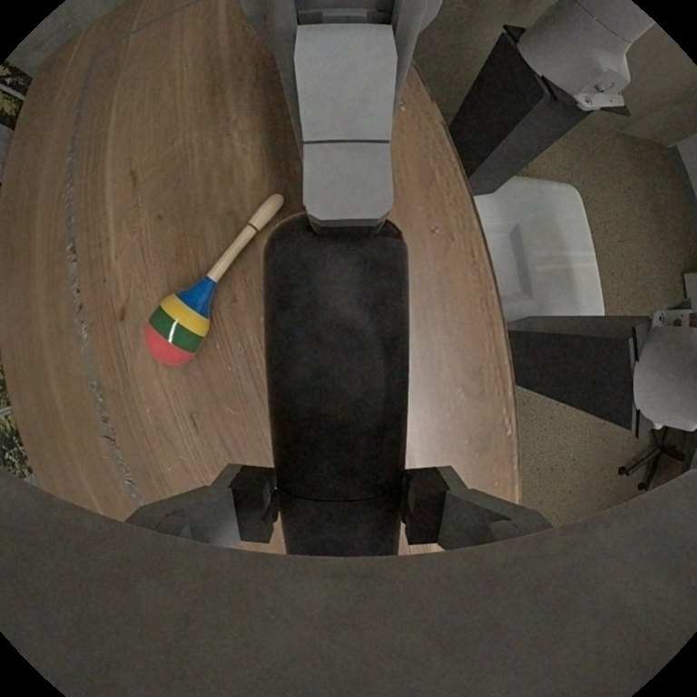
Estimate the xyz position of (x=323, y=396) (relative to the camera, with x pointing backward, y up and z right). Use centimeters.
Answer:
(-7.6, -1.2, -0.6)

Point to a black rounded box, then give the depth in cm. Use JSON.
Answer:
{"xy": [358, 365], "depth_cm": 7.5}

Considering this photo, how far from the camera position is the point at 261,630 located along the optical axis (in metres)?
0.02

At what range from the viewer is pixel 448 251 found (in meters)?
0.28

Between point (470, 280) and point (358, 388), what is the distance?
25.2 centimetres

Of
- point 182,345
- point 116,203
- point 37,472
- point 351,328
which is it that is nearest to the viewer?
point 351,328

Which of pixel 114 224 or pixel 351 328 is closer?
pixel 351 328

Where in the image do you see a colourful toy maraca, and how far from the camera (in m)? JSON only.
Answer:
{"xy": [184, 309], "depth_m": 0.237}

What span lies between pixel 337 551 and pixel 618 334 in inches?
18.75

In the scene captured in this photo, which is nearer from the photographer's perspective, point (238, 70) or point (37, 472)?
point (238, 70)

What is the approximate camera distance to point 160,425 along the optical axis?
0.29 metres

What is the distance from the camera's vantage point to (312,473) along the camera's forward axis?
3.00 inches

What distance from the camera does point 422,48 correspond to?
2.125 feet

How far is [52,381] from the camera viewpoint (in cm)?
28.7

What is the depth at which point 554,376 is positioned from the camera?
50.6cm

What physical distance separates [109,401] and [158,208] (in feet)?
0.76

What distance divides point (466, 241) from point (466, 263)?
2.3cm

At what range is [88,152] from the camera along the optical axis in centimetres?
26.1

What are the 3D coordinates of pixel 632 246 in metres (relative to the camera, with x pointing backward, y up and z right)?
(-1.121, 0.560, 1.555)
